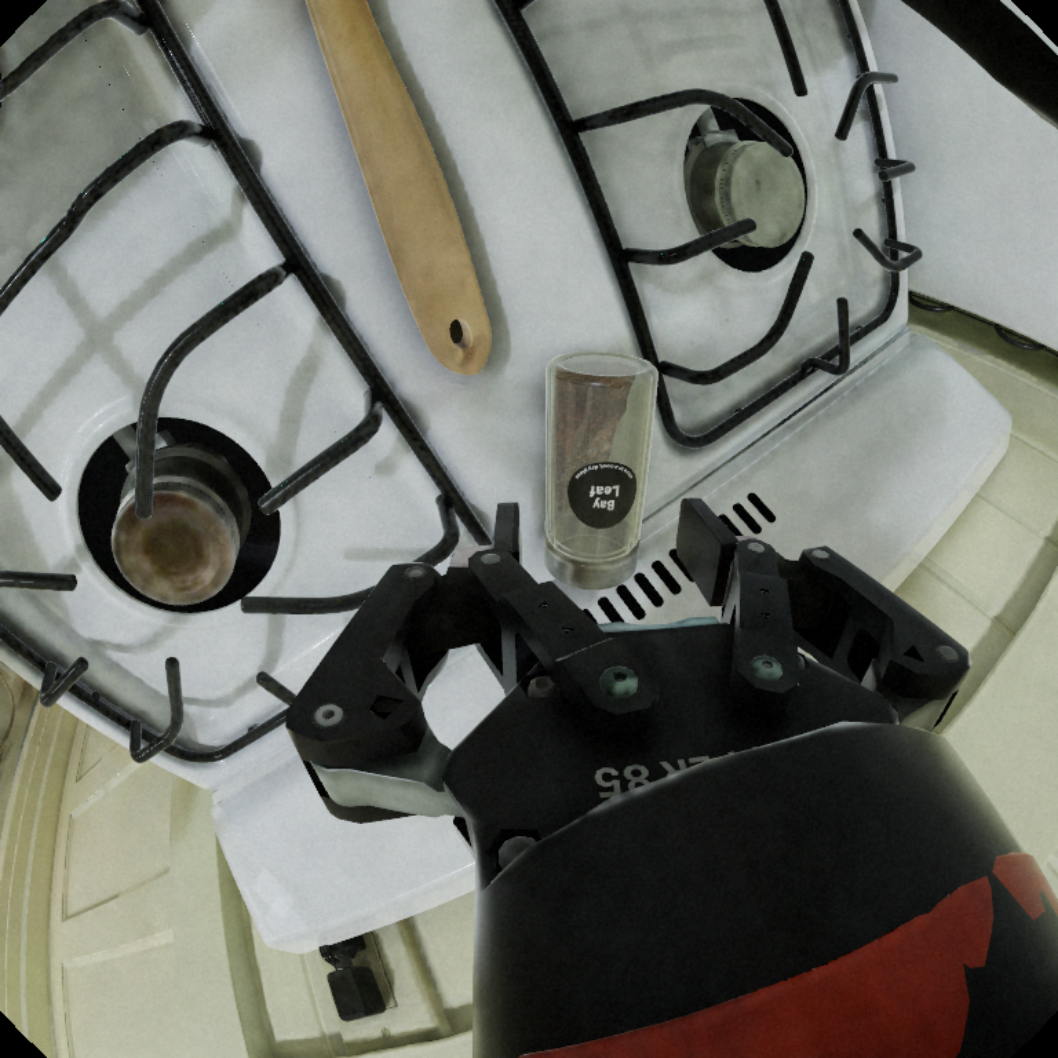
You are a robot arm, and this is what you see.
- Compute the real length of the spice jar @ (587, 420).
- 85mm
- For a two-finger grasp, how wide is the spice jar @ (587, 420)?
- 41mm
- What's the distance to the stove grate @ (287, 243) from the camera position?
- 127mm
